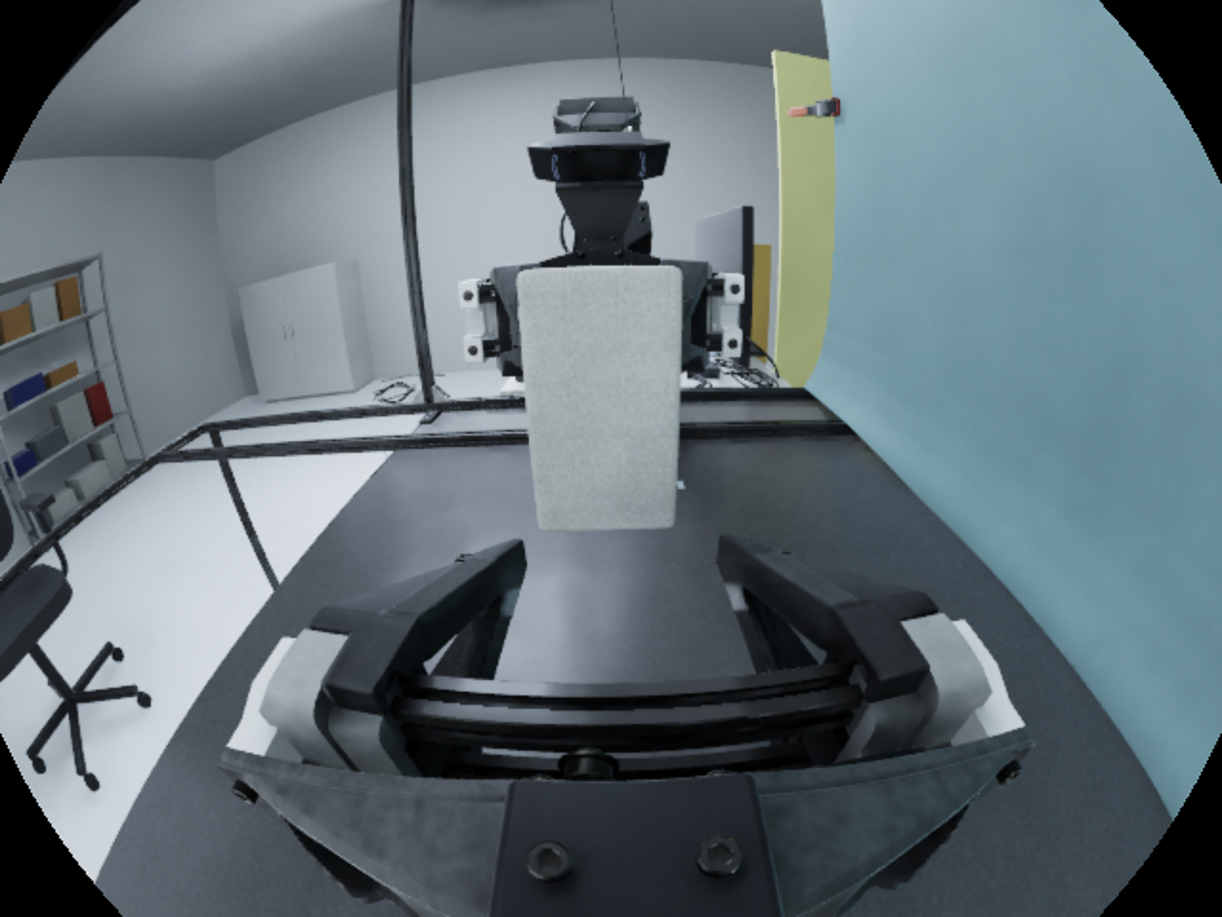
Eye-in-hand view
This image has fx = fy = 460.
The white sponge at pixel (x=598, y=465) has a width of 2.2 inches.
The range from the camera to the white sponge at pixel (x=598, y=465) is 7.0 inches.
